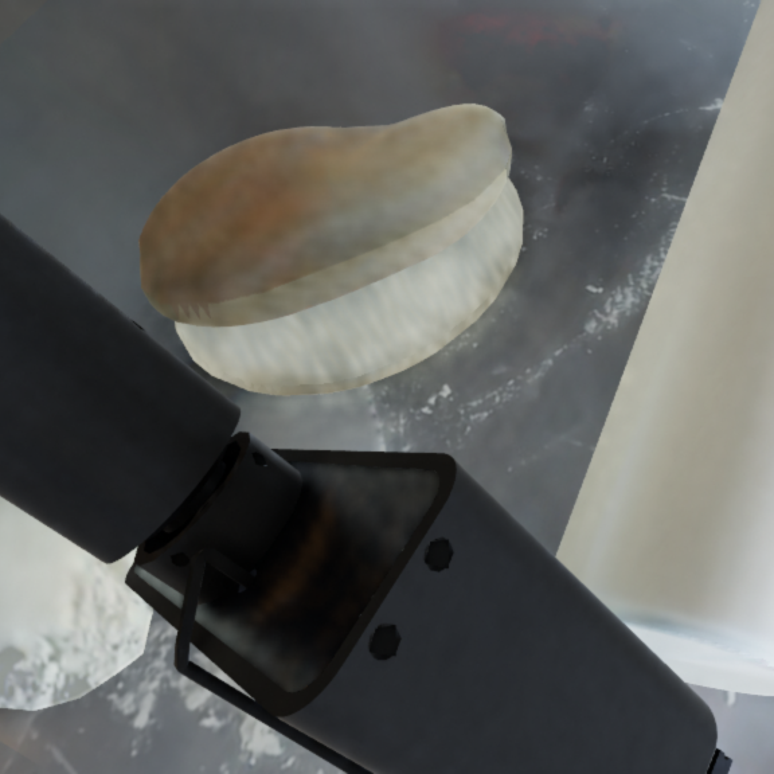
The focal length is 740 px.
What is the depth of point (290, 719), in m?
0.107
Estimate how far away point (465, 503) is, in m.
0.120
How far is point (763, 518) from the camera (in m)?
0.218
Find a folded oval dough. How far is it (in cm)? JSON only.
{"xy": [363, 203], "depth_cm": 27.3}
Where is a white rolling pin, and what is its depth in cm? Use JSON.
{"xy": [747, 362], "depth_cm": 23.9}
